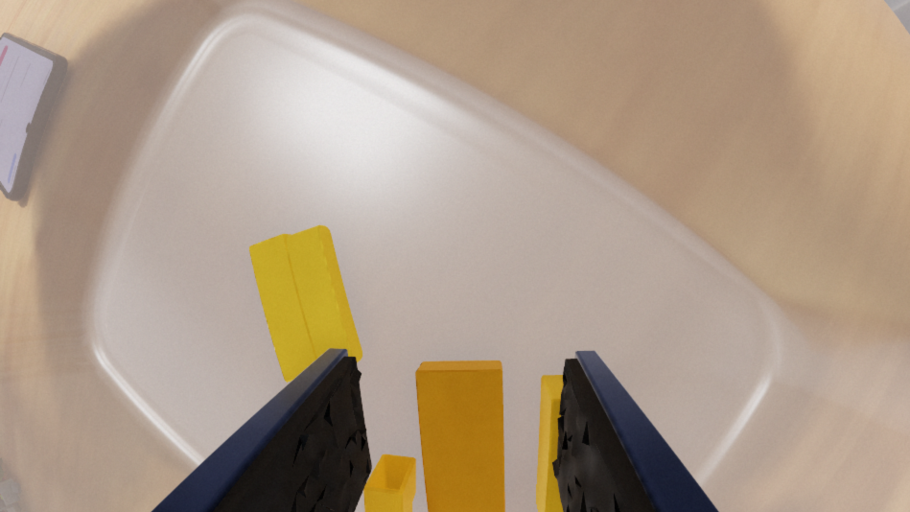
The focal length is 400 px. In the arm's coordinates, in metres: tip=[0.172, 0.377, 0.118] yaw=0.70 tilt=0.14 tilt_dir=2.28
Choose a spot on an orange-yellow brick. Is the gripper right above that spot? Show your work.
Orange-yellow brick: pixel (456, 402)
Where the gripper would land: (466, 386)
Gap right in the image: about -0.002 m
Gap up in the image: about -0.004 m
Image right, in the arm's axes = (cos(yaw), sin(yaw)) = (cos(0.70), sin(0.70)) = (0.765, 0.644)
Image up, in the arm's axes = (-sin(yaw), cos(yaw)) = (-0.644, 0.765)
Move = gap right * image right + gap up * image up = -0.002 * (0.765, 0.644) + (-0.004) * (-0.644, 0.765) = (0.001, -0.004) m
Target = tip + move = (0.172, 0.377) + (0.001, -0.004) = (0.173, 0.373) m
Length of the move = sqrt(0.001^2 + (-0.004)^2) = 0.004 m
Lined up (within 0.02 m)? 0.004 < 0.02, so yes
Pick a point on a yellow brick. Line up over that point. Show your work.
Yellow brick: pixel (311, 265)
Where the gripper would land: (466, 386)
Gap right in the image: about -0.039 m
Gap up in the image: about 0.029 m
Image right, in the arm's axes = (cos(yaw), sin(yaw)) = (cos(0.70), sin(0.70)) = (0.765, 0.644)
Image up, in the arm's axes = (-sin(yaw), cos(yaw)) = (-0.644, 0.765)
Move = gap right * image right + gap up * image up = -0.039 * (0.765, 0.644) + 0.029 * (-0.644, 0.765) = (-0.049, -0.003) m
Target = tip + move = (0.172, 0.377) + (-0.049, -0.003) = (0.123, 0.374) m
Length of the move = sqrt((-0.049)^2 + (-0.003)^2) = 0.049 m
Lined up before the move (within 0.02 m)? 0.049 >= 0.02, so no
